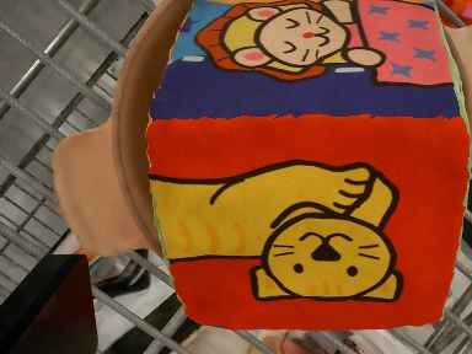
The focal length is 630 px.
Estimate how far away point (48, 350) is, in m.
0.103
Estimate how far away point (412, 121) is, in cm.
14.6
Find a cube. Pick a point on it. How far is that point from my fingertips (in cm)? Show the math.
Where the fingertips would meet: pixel (311, 267), depth ≈ 13.6 cm
Cube: pixel (312, 108), depth ≈ 14.7 cm
Forward = object depth − fingertip depth = 14.7 − 13.6 = 1.1 cm
Right of the fingertips ≈ 0.0 cm
Down from the fingertips ≈ -3.6 cm
Straight-line distance = √(forward² + right² + down²) = √(1.1² + 0.0² + (-3.6)²) = 3.8 cm
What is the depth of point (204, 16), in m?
0.186
